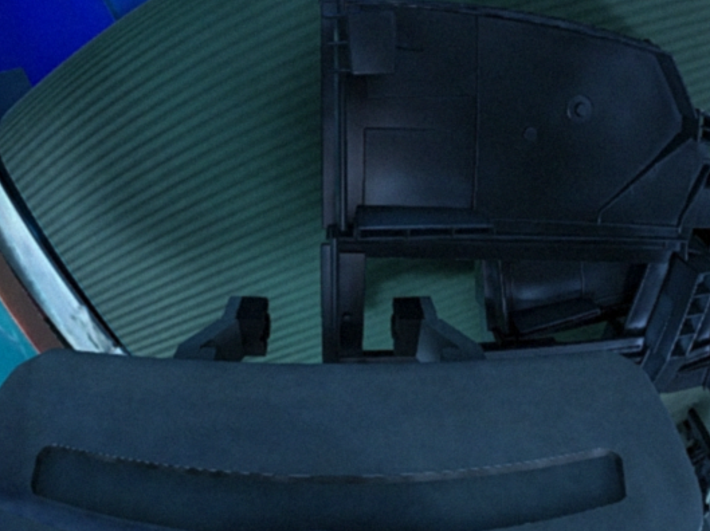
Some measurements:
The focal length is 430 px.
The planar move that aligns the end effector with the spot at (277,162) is 2.6 cm left and 4.3 cm up.
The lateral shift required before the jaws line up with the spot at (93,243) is 13.7 cm left.
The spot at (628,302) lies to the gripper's right.
